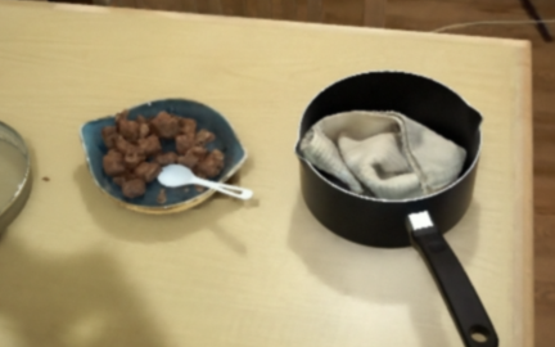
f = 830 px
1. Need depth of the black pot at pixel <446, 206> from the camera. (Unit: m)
about 0.882 m
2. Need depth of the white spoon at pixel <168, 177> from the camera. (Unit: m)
about 0.999 m
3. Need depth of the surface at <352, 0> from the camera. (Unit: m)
about 2.483 m
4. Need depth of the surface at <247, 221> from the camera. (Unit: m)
about 0.962 m
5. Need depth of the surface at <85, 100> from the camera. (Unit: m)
about 1.114 m
